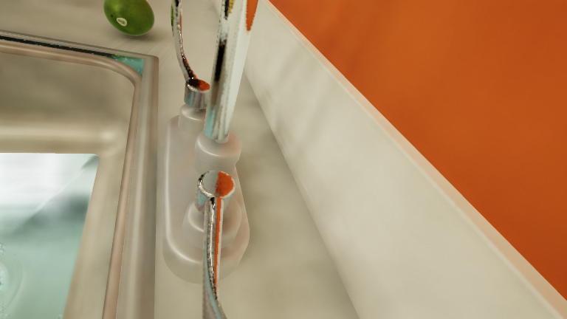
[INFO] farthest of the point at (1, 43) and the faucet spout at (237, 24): the point at (1, 43)
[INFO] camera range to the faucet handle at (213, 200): 0.118 m
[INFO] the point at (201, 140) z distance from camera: 0.168 m
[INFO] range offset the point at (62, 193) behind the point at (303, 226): 0.068 m
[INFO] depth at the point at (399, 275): 0.140 m
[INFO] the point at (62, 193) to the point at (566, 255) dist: 0.398 m
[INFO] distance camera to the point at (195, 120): 0.199 m
